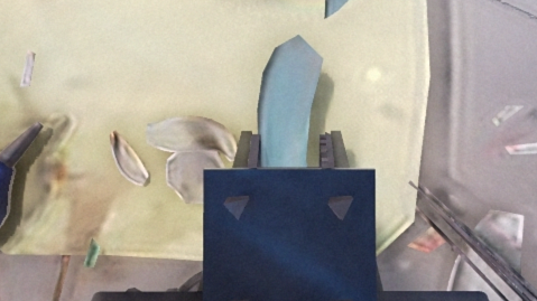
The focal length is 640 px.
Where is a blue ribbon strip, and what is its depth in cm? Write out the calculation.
Pixel: (288, 119)
Opposite edges: (258, 97), (311, 105)
Apparent size = √((311 − 258)² + (105 − 97)²) = 54 px
Real size ≈ 1.9 cm
Distance = focal length × real size ÷ apparent size = 640 × 1.9 ÷ 54 = 22.5 cm
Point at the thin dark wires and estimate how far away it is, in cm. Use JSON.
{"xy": [433, 199], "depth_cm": 24.5}
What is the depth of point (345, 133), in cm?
25.1
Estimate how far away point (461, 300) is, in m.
0.124
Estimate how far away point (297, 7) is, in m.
0.262
